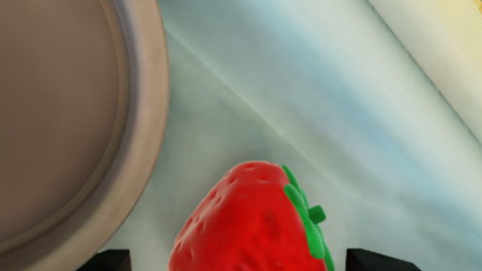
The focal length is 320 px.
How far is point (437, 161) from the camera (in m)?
0.05
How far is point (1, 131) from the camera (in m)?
0.05
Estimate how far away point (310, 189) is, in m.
0.11
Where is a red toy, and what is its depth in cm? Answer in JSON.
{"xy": [259, 216], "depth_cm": 6.8}
